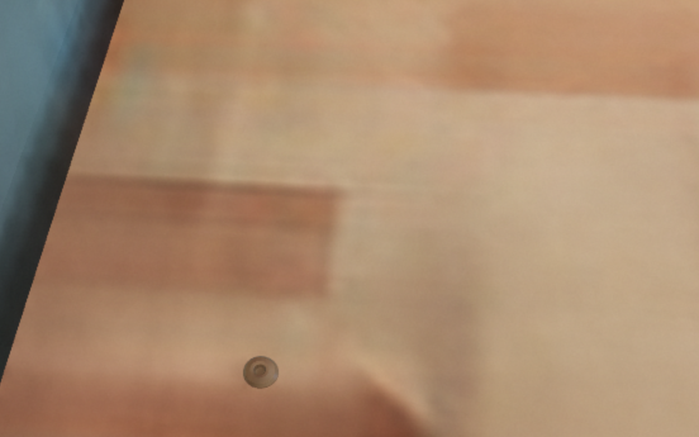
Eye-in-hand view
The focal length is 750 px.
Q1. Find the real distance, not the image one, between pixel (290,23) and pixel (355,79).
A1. Taking depth into account, pixel (290,23) and pixel (355,79) are 1.0 in apart.

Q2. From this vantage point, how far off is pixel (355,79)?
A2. The camera sees pixel (355,79) at a depth of 7.4 in.

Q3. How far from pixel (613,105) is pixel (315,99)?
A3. Straight-line distance, pixel (315,99) to pixel (613,105): 2.8 in.

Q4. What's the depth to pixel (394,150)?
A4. Relative to the camera, pixel (394,150) sits at a depth of 6.9 in.

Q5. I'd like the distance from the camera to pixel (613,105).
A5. The distance from the camera to pixel (613,105) comes out to 7.1 in.

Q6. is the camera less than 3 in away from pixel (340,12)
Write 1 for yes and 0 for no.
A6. 0

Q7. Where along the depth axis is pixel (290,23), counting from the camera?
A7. The range from the camera to pixel (290,23) is 7.8 in.

